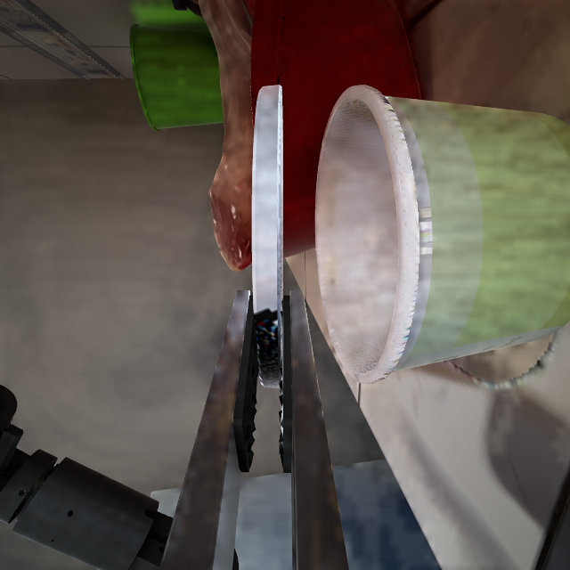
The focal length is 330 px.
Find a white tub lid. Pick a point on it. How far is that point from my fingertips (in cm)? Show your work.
Where the fingertips would meet: at (270, 321), depth: about 11.2 cm
White tub lid: at (265, 191), depth: about 9.1 cm
Forward = object depth - fingertip depth = 9.1 - 11.2 = -2.1 cm
Right of the fingertips: about 0.0 cm
Down from the fingertips: about -3.7 cm
Total distance = sqrt(forward^2 + right^2 + down^2) = sqrt((-2.1)^2 + 0.0^2 + (-3.7)^2) = 4.3 cm
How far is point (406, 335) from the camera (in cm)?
10.1
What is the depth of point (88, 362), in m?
1.464
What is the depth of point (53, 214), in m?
1.255
